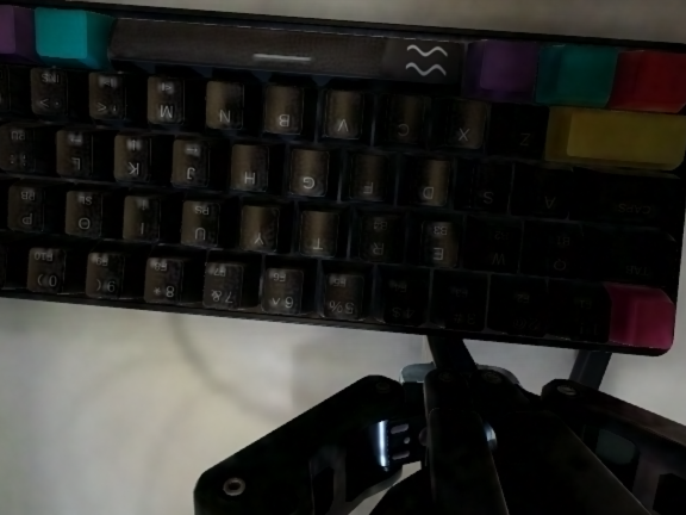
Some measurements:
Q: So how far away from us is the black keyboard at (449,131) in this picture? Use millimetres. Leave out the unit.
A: 137
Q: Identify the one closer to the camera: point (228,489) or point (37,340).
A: point (228,489)
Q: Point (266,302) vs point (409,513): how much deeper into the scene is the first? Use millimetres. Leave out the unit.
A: 58
